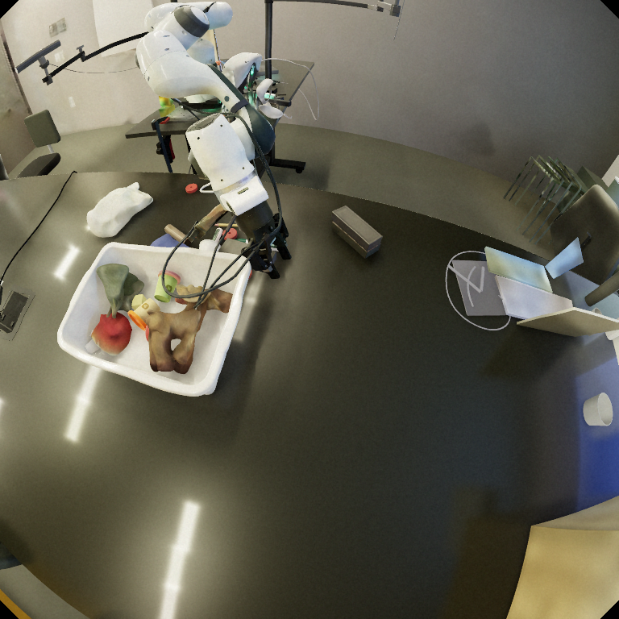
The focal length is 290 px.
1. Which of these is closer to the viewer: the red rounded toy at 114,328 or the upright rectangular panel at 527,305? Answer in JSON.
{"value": "red rounded toy"}
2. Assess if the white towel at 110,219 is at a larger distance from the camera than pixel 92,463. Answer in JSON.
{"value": true}
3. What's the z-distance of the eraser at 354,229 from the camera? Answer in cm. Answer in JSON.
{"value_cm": 66.1}
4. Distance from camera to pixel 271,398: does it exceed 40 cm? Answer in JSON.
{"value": true}
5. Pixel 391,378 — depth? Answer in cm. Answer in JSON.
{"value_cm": 54.5}
